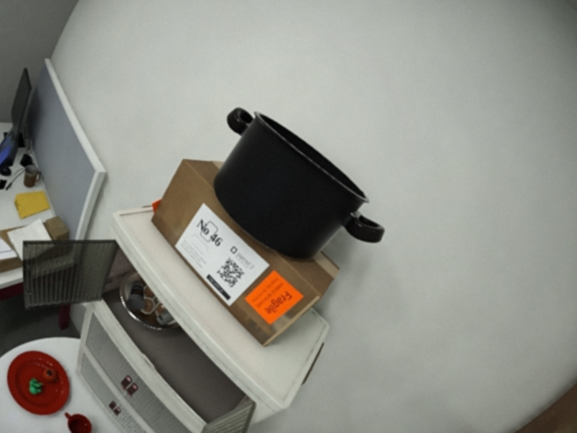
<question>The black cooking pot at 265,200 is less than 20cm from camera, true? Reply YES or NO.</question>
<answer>NO.</answer>
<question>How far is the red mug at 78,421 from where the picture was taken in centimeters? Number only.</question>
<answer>54.4</answer>
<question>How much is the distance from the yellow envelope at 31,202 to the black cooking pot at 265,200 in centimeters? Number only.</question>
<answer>158.3</answer>
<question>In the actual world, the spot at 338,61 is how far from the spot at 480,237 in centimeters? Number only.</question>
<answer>52.6</answer>
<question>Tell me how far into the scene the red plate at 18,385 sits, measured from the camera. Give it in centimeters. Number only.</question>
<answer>46.0</answer>
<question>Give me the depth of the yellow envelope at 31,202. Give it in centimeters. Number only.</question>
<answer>103.7</answer>
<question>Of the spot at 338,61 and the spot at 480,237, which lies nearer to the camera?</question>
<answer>spot at 480,237</answer>
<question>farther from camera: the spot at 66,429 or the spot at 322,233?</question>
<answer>spot at 66,429</answer>
